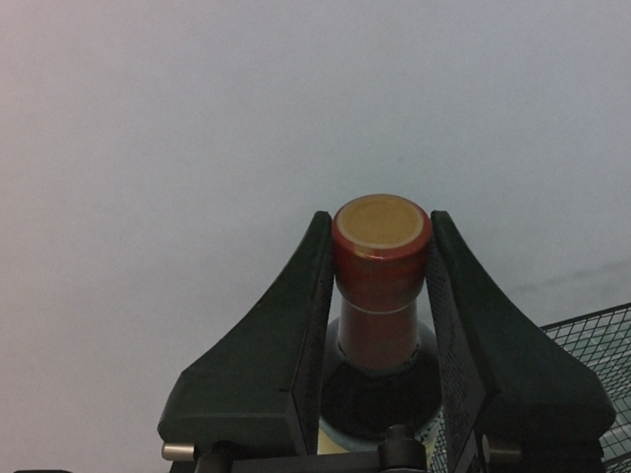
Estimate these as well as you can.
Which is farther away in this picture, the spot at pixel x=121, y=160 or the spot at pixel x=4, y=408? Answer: the spot at pixel x=4, y=408
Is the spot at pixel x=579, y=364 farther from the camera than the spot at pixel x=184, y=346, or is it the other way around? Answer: the spot at pixel x=184, y=346
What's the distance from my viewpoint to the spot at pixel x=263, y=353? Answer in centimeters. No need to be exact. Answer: around 9 cm
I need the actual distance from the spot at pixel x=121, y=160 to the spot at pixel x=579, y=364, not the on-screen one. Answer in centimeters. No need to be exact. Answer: around 24 cm
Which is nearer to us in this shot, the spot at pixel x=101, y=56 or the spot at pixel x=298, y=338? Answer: the spot at pixel x=298, y=338
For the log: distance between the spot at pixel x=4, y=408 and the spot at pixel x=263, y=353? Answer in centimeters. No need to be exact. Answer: around 37 cm
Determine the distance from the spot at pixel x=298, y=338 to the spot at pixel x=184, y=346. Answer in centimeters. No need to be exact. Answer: around 30 cm
